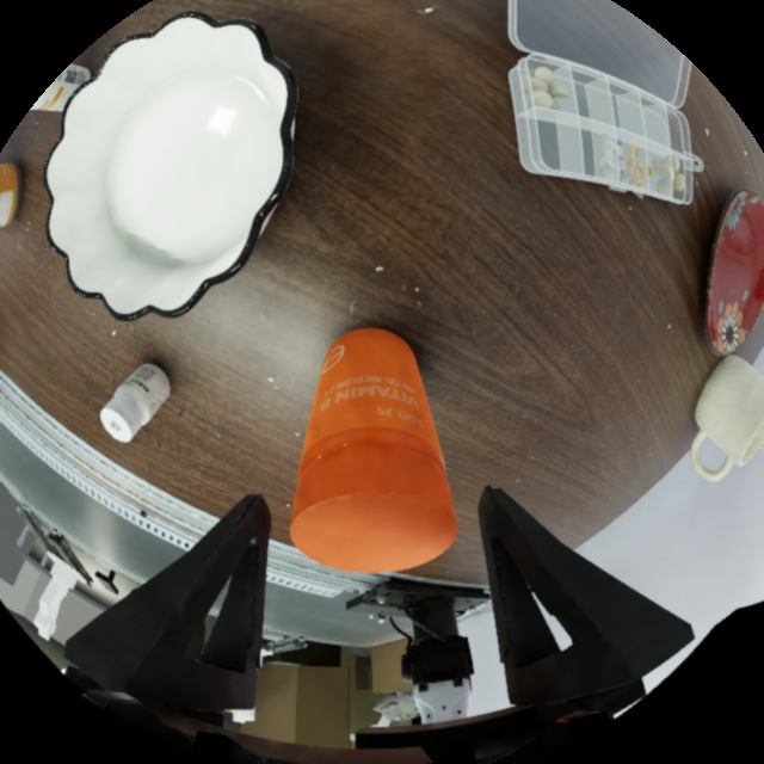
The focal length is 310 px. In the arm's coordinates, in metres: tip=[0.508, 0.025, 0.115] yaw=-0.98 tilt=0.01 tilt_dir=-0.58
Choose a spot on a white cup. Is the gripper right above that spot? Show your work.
White cup: at (722, 395)
Where the gripper would land: (370, 373)
Offset right in the picture ≈ 0.353 m
Offset up in the picture ≈ -0.018 m
Picture right, in the arm's axes = (cos(yaw), sin(yaw)) = (cos(-0.98), sin(-0.98)) = (0.557, -0.830)
Picture up, in the arm's axes = (-sin(yaw), cos(yaw)) = (0.830, 0.557)
Move = offset right × picture right + offset up × picture up = 0.353 × (0.557, -0.830) + (-0.018) × (0.830, 0.557) = (0.182, -0.303) m
Goal = tip + move = (0.508, 0.025) + (0.182, -0.303) = (0.690, -0.278) m
Distance to move = √(0.182² + (-0.303)²) = 0.353 m
Lined up (within 0.02 m)? 0.353 ≥ 0.02, so no
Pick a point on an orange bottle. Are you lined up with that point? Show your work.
Orange bottle: at (390, 408)
Where the gripper would land: (370, 373)
Offset right in the picture ≈ 0.007 m
Offset up in the picture ≈ 0.027 m (measured in the arm's xy plane; from this camera angle, the point appears below the landing spot)
Picture right, in the arm's axes = (cos(yaw), sin(yaw)) = (cos(-0.98), sin(-0.98)) = (0.557, -0.830)
Picture up, in the arm's axes = (-sin(yaw), cos(yaw)) = (0.830, 0.557)
Move = offset right × picture right + offset up × picture up = 0.007 × (0.557, -0.830) + 0.027 × (0.830, 0.557) = (0.026, 0.009) m
Goal = tip + move = (0.508, 0.025) + (0.026, 0.009) = (0.534, 0.034) m
Distance to move = √(0.026² + 0.009²) = 0.028 m
Lined up (within 0.02 m)? 0.028 ≥ 0.02, so no
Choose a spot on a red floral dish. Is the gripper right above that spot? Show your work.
Red floral dish: at (721, 327)
Where the gripper would land: (370, 373)
Offset right in the picture ≈ 0.322 m
Offset up in the picture ≈ 0.047 m
Picture right, in the arm's axes = (cos(yaw), sin(yaw)) = (cos(-0.98), sin(-0.98)) = (0.557, -0.830)
Picture up, in the arm's axes = (-sin(yaw), cos(yaw)) = (0.830, 0.557)
Move = offset right × picture right + offset up × picture up = 0.322 × (0.557, -0.830) + 0.047 × (0.830, 0.557) = (0.218, -0.241) m
Goal = tip + move = (0.508, 0.025) + (0.218, -0.241) = (0.726, -0.216) m
Distance to move = √(0.218² + (-0.241)²) = 0.325 m
Lined up (within 0.02 m)? 0.325 ≥ 0.02, so no
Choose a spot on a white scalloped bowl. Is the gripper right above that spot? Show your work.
White scalloped bowl: at (173, 153)
Where the gripper would land: (370, 373)
Offset right in the picture ≈ -0.095 m
Offset up in the picture ≈ 0.133 m
Picture right, in the arm's axes = (cos(yaw), sin(yaw)) = (cos(-0.98), sin(-0.98)) = (0.557, -0.830)
Picture up, in the arm's axes = (-sin(yaw), cos(yaw)) = (0.830, 0.557)
Move = offset right × picture right + offset up × picture up = -0.095 × (0.557, -0.830) + 0.133 × (0.830, 0.557) = (0.057, 0.153) m
Goal = tip + move = (0.508, 0.025) + (0.057, 0.153) = (0.565, 0.178) m
Distance to move = √(0.057² + 0.153²) = 0.163 m
Lined up (within 0.02 m)? 0.163 ≥ 0.02, so no
